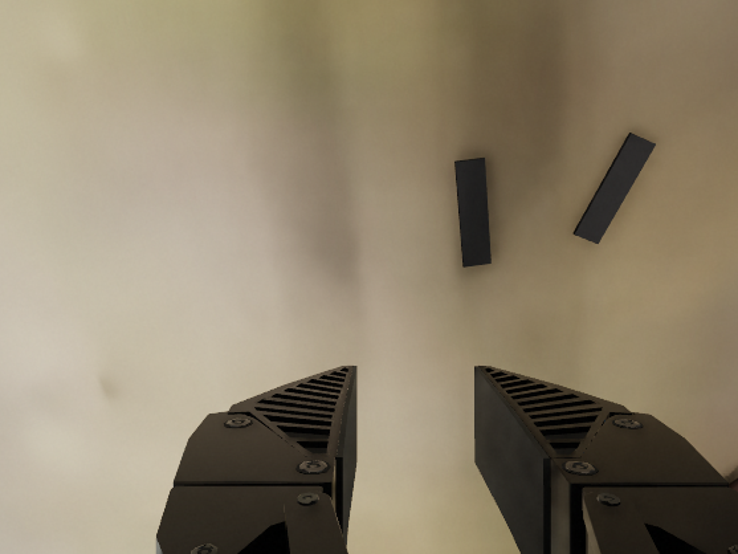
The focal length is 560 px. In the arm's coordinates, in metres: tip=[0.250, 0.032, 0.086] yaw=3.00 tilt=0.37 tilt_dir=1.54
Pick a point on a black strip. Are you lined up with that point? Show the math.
Black strip: pixel (477, 199)
Spot straight below the gripper: (400, 325)
Error right in the picture ≈ 0.025 m
Error up in the picture ≈ 0.049 m
Picture right, in the arm's axes = (cos(yaw), sin(yaw)) = (cos(3.00), sin(3.00)) = (-0.990, 0.141)
Picture up, in the arm's axes = (-sin(yaw), cos(yaw)) = (-0.141, -0.990)
Move = error right × picture right + error up × picture up = 0.025 × (-0.990, 0.141) + 0.049 × (-0.141, -0.990) = (-0.032, -0.045) m
Goal = tip + move = (0.250, 0.032) + (-0.032, -0.045) = (0.218, -0.013) m
Length of the move = √((-0.032)² + (-0.045)²) = 0.055 m
Lined up (within 0.02 m)? 0.055 ≥ 0.02, so no
